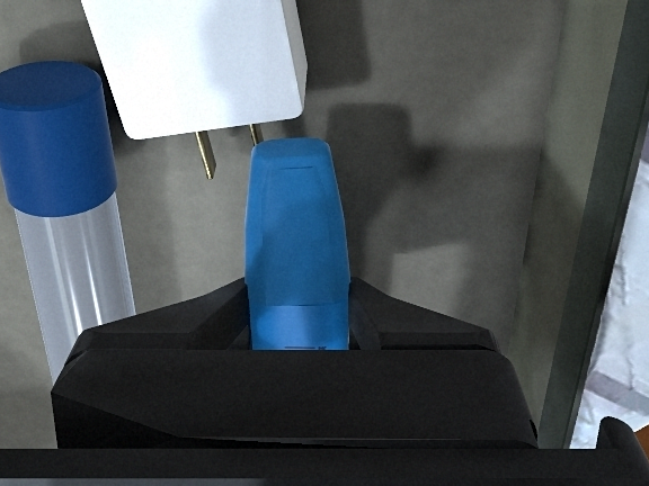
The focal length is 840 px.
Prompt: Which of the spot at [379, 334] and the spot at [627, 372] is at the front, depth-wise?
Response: the spot at [379, 334]

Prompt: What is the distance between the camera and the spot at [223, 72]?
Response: approx. 17.0 cm

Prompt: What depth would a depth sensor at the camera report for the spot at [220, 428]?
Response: approx. 12.0 cm

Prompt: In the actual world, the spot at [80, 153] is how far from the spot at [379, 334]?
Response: approx. 8.7 cm

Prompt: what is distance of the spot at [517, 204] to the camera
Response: approx. 21.6 cm

